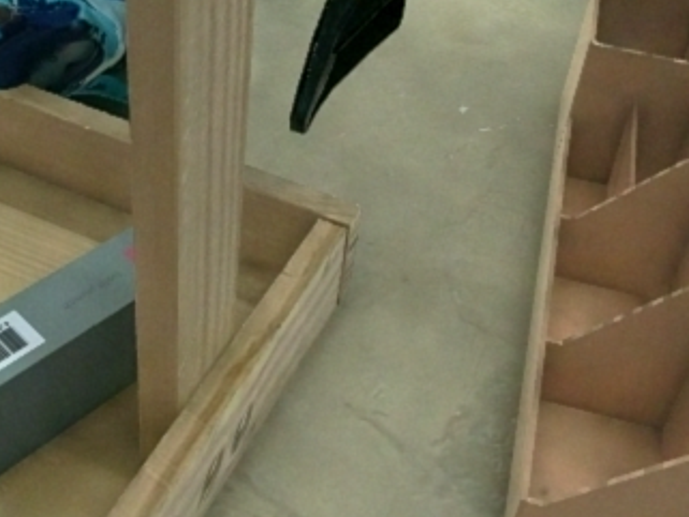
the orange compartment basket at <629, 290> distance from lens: 49.8 cm
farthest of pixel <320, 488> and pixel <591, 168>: pixel <591, 168>
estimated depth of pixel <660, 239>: 47.2 cm
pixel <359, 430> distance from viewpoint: 42.9 cm
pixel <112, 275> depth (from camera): 40.0 cm
